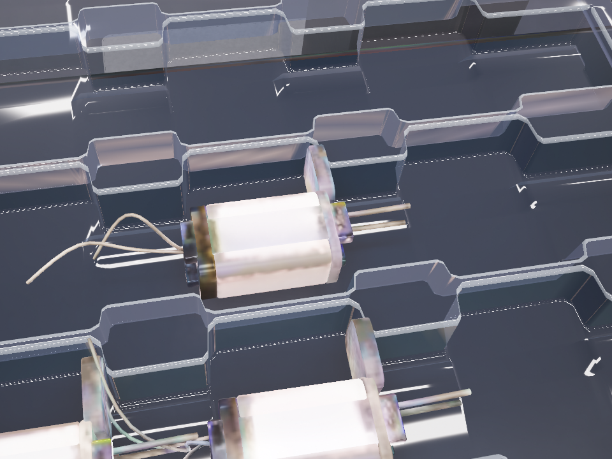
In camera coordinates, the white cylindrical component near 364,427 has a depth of one hundred eighty-eight millimetres.
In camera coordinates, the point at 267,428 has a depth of one hundred eighty-five millimetres.
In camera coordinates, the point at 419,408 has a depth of two hundred five millimetres.
